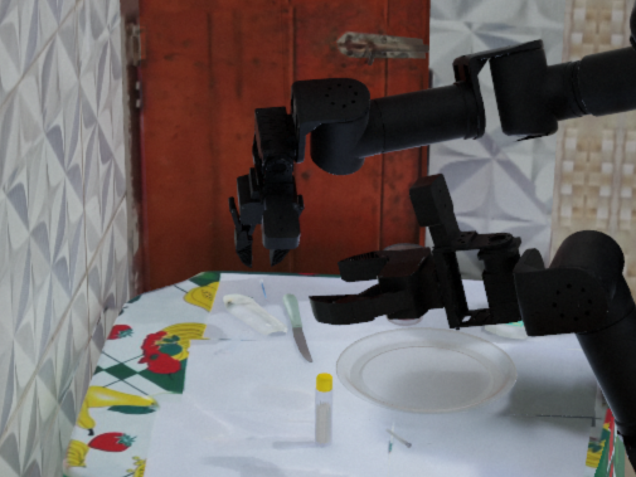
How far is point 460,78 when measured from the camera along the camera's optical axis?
2783 millimetres

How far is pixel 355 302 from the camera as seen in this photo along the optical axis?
226.3 centimetres

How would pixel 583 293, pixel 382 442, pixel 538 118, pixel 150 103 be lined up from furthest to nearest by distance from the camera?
pixel 150 103, pixel 538 118, pixel 382 442, pixel 583 293

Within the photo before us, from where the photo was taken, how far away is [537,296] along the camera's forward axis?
2181 millimetres

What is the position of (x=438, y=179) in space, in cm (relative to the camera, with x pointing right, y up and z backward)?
(13.4, 6.6, -225.1)

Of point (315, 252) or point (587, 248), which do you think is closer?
point (587, 248)

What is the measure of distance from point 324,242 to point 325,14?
35.7cm

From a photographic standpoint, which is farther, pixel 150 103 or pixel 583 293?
pixel 150 103

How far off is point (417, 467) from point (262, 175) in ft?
1.675

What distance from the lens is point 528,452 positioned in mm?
2512

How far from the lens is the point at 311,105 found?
2665 mm

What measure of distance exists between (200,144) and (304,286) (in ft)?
0.873

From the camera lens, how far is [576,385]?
8.765 feet

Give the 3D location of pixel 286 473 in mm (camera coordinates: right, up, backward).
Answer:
(-38, -286, -2460)

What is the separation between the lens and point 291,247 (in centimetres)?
269.9

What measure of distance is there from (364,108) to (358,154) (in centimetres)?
7.8

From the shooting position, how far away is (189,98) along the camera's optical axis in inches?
116.95
